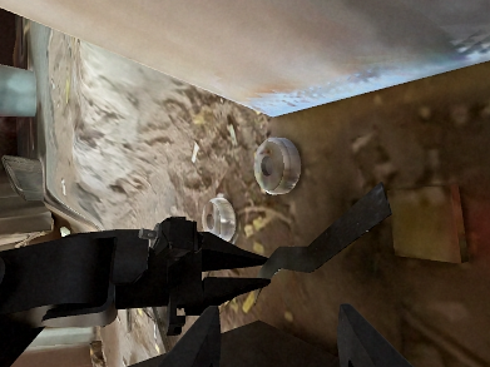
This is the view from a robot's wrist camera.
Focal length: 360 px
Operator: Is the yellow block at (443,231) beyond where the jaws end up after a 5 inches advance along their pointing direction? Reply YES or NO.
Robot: YES.
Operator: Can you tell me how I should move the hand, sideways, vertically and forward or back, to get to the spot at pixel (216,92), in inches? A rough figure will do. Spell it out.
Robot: Three inches left, zero inches up, fifteen inches forward.
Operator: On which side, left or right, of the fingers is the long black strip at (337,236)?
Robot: Right.
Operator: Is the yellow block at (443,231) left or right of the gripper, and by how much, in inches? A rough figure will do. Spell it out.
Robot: Six inches right.
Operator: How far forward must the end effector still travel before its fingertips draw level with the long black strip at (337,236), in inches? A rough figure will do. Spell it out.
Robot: Five inches.
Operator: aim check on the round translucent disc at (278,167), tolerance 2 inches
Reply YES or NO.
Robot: NO.
